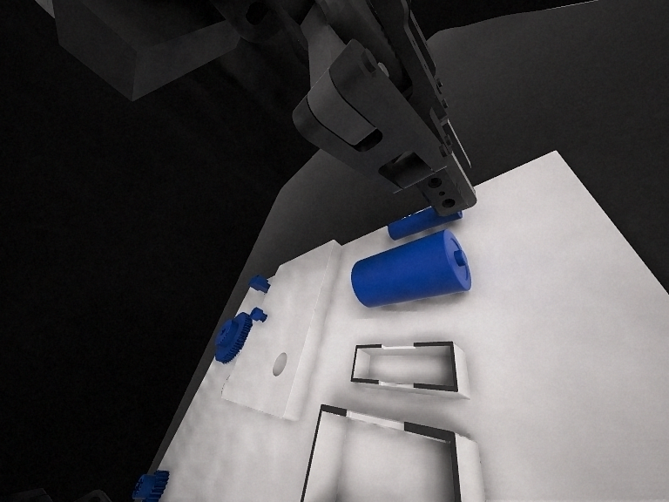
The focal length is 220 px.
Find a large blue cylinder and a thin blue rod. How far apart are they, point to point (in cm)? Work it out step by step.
Large blue cylinder: pixel (383, 281), depth ≈ 12.2 cm
Thin blue rod: pixel (427, 222), depth ≈ 15.2 cm
Offset in the image plane ≈ 5.2 cm
Depth offset = 15.2 − 12.2 = 3.0 cm
Total distance = √(offset in the image plane² + depth offset²) = √(5.2² + 3.0²) = 6.0 cm
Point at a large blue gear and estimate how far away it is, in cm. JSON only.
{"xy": [227, 340], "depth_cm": 26.8}
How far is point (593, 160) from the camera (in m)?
0.116
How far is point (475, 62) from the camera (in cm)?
28.0
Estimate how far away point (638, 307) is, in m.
0.074
